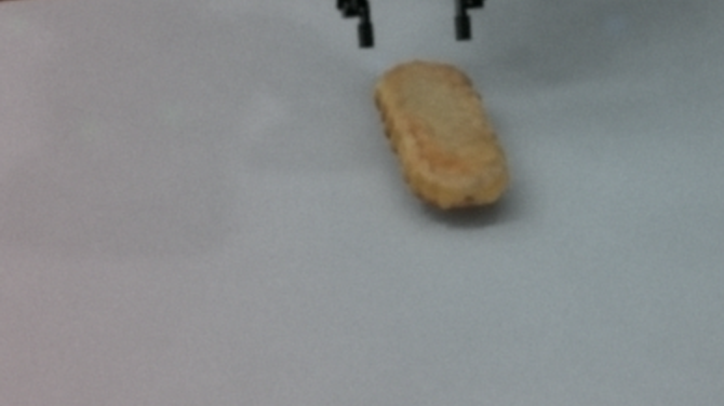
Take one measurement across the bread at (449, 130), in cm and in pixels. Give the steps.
True size ~ 6.6 cm
Opposite edges: (394, 154), (486, 115)
Size in the image = sqrt((486 - 394)**2 + (154 - 115)**2) = 100 px
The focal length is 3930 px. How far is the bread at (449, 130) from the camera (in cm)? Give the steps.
Distance from the camera = focal length * true size / size in the image = 3930 * 6.6 / 100 = 259.4 cm
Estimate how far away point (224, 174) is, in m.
2.531
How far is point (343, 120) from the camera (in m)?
2.598
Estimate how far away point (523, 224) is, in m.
2.514
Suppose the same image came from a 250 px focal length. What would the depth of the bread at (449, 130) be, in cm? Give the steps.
Distance from the camera = focal length * true size / size in the image = 250 * 6.6 / 100 = 16.5 cm
